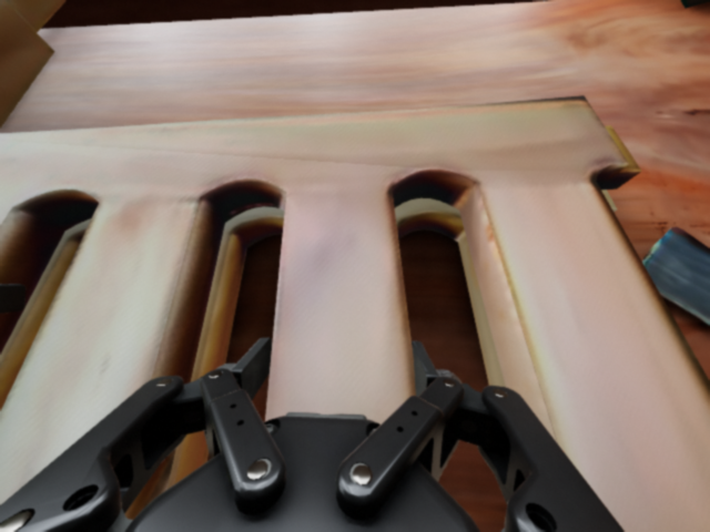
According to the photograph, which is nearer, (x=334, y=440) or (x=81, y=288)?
(x=334, y=440)

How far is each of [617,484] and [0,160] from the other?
1.627 feet

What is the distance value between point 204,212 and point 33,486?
0.557 ft

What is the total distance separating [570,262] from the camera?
6.03 inches

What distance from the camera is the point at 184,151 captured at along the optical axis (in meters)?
0.208

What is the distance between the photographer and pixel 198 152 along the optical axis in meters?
0.206

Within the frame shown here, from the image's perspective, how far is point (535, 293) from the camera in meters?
0.147

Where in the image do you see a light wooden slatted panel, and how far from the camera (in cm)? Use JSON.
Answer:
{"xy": [219, 305], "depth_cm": 19.4}

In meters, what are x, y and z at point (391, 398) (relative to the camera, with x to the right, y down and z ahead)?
(0.020, 0.072, 0.127)

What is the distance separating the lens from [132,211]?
18.3 centimetres

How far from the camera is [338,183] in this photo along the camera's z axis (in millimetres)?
186

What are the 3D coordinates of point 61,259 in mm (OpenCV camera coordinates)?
(-266, -6, 213)

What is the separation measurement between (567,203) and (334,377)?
202 millimetres

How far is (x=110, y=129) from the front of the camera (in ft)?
0.734

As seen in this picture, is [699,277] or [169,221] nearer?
[169,221]

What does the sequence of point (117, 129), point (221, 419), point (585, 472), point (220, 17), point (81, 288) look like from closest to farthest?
point (221, 419) → point (585, 472) → point (81, 288) → point (117, 129) → point (220, 17)

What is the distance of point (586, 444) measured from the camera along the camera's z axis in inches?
4.58

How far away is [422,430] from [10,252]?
32.1cm
